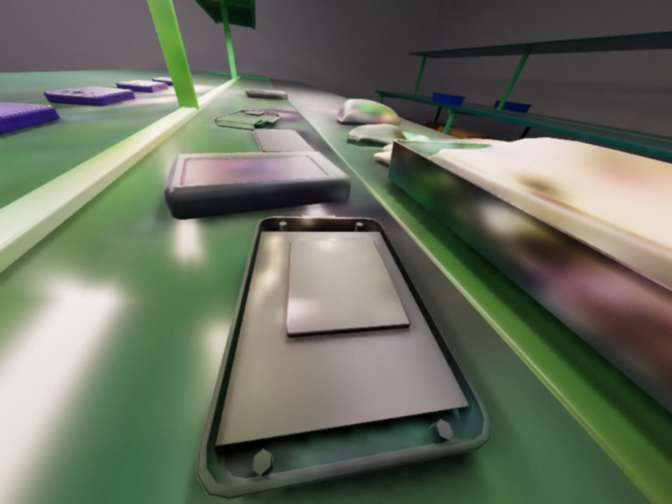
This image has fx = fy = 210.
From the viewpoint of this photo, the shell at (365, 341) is 0.118 m away.
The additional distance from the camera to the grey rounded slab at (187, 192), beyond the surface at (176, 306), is 0.062 m.
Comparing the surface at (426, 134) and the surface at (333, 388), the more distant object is the surface at (426, 134).
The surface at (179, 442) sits 0.090 m from the camera.
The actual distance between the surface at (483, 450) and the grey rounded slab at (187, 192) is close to 0.276 m.
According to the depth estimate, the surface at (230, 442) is 0.081 m from the camera.
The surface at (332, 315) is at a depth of 0.123 m.
